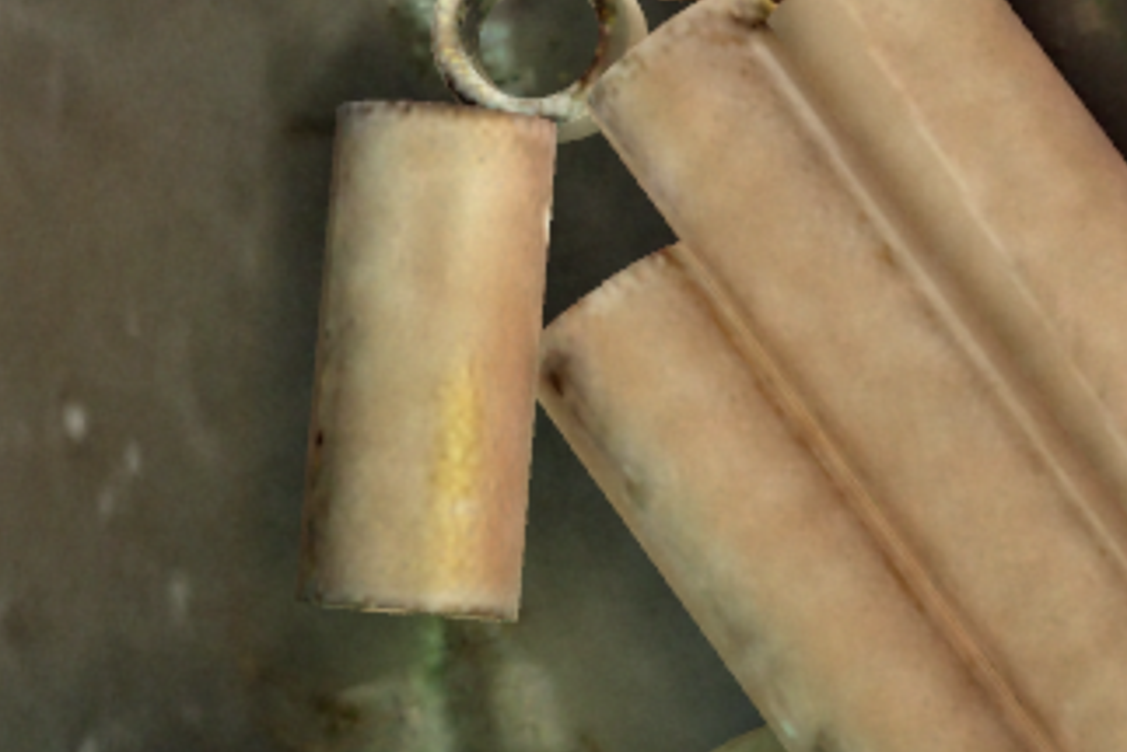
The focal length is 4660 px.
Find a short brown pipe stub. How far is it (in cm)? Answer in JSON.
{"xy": [428, 355], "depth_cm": 41.2}
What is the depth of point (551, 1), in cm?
44.1
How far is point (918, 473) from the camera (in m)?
0.41
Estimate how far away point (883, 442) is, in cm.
41.4
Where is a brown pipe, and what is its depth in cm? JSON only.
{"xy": [1104, 662], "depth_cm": 40.8}
